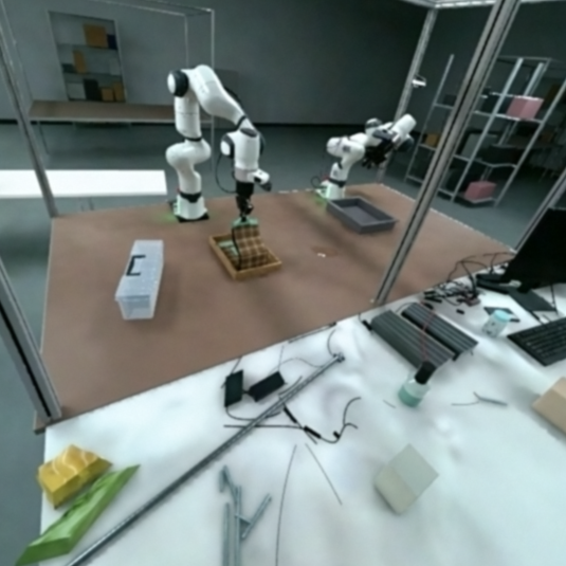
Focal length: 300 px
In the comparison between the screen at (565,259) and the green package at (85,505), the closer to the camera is the green package.
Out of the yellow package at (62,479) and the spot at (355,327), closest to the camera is the yellow package at (62,479).
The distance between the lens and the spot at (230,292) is 1.217 m.
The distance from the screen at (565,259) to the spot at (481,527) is 1.102 m.
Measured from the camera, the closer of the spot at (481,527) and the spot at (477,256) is the spot at (481,527).
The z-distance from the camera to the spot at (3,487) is 1.200 m.
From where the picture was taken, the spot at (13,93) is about 1.122 m away.
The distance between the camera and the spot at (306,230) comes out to 1.737 m.
